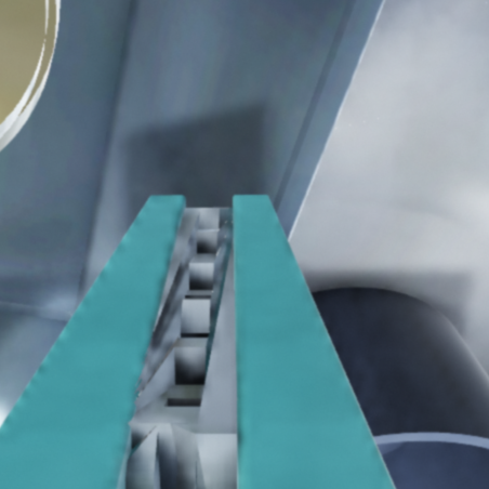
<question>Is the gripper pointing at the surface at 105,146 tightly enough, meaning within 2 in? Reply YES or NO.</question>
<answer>YES.</answer>
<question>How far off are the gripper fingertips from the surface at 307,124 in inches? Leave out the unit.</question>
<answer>1.4</answer>
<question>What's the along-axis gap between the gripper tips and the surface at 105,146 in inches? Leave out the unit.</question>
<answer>3.3</answer>
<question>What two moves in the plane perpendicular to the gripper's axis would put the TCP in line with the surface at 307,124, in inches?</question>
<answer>right: 0.5 / up: 0.6</answer>
